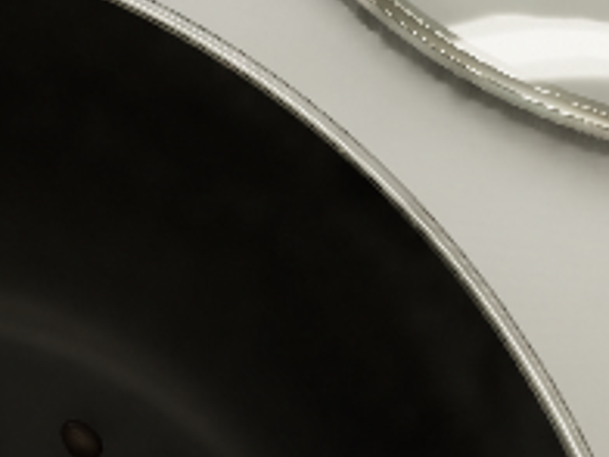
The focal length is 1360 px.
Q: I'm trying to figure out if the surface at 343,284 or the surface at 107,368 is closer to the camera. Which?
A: The surface at 343,284 is nearer the lens.
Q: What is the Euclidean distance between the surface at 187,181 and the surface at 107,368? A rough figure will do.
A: They're about 0.06 m apart.
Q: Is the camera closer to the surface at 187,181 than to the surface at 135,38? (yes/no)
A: no
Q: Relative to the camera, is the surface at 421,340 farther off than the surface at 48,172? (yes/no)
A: no
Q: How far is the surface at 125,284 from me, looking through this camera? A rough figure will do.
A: About 0.26 m from the camera.
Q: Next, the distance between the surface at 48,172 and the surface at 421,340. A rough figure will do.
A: Somewhere around 0.08 m.
